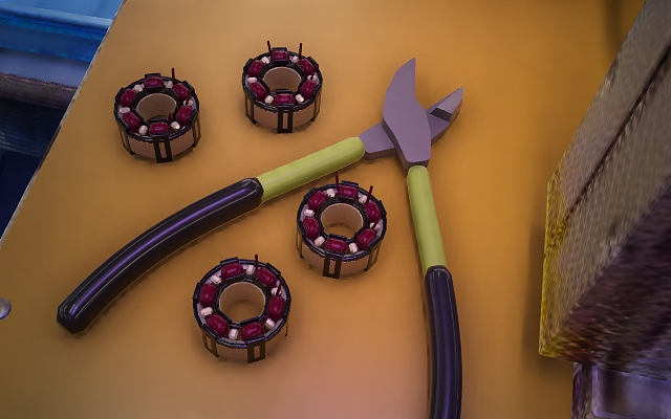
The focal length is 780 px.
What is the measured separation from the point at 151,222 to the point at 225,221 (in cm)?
2.3

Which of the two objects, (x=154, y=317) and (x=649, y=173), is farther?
(x=154, y=317)

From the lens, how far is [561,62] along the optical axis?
0.949ft

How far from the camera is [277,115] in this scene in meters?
0.25

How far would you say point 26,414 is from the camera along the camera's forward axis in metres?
0.20

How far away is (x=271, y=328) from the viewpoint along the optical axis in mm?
209

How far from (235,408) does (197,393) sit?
11 millimetres

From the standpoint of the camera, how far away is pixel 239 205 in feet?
0.77

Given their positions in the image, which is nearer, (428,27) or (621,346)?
(621,346)

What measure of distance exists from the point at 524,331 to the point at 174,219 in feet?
0.35

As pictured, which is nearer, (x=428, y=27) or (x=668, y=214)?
(x=668, y=214)

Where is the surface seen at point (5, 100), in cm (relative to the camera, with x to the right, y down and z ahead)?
(-24.0, -8.0, 56.7)

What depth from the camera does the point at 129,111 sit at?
0.804ft

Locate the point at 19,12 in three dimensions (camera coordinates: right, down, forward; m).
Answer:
(-0.204, -0.128, 0.503)

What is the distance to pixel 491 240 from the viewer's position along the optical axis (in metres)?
0.24

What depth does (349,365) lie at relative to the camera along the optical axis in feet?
0.72

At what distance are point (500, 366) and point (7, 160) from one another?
0.90 metres

